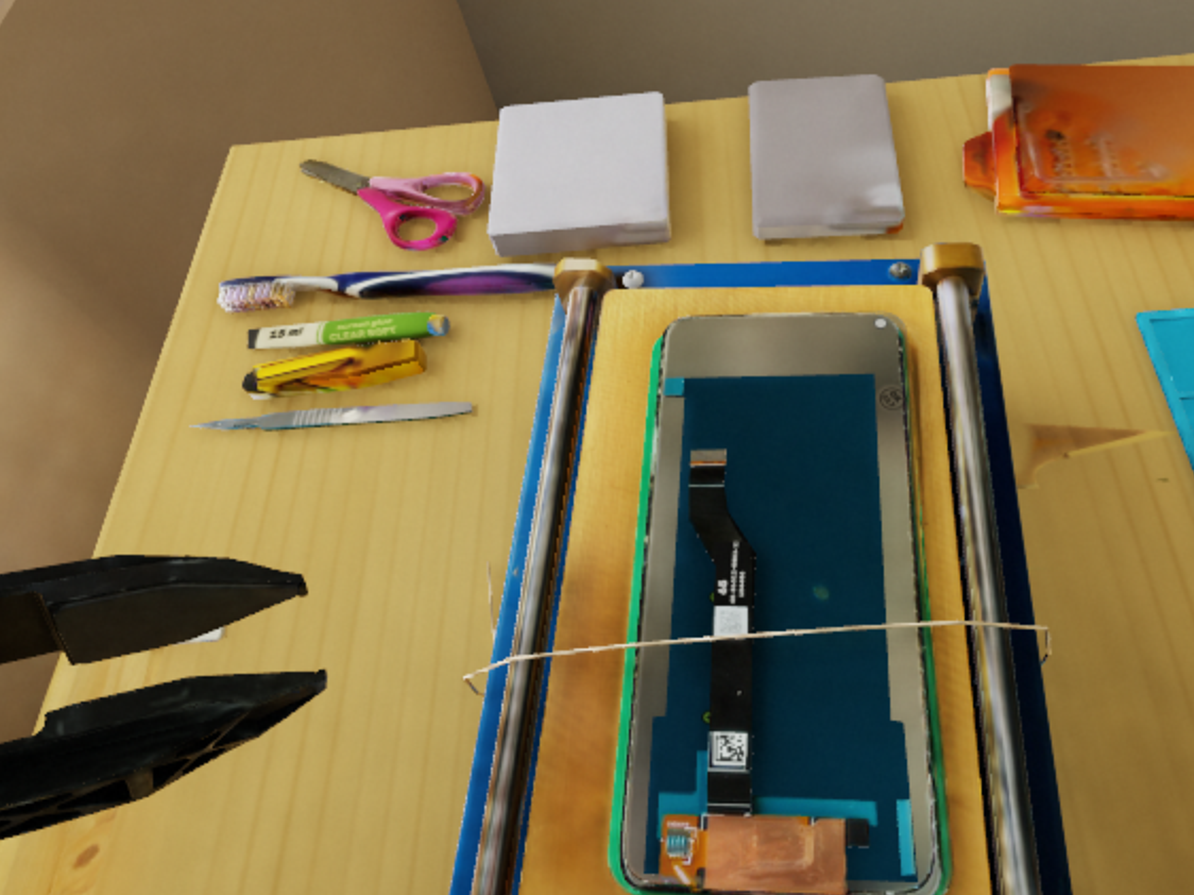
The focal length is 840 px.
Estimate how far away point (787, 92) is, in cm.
47.0
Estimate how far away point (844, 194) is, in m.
0.429
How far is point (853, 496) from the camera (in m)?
0.236
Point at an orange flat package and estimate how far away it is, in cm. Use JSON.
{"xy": [1054, 128], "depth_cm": 43.8}
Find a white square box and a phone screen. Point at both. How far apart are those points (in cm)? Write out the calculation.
White square box: pixel (617, 154), depth ≈ 44.9 cm
Phone screen: pixel (825, 460), depth ≈ 24.2 cm
Gap across the image ≈ 17.9 cm
Depth gap = 44.9 − 24.2 = 20.7 cm
Total distance = √(gap across the image² + depth gap²) = √(17.9² + 20.7²) = 27.4 cm
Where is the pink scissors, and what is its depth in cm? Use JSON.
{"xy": [442, 213], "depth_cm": 45.5}
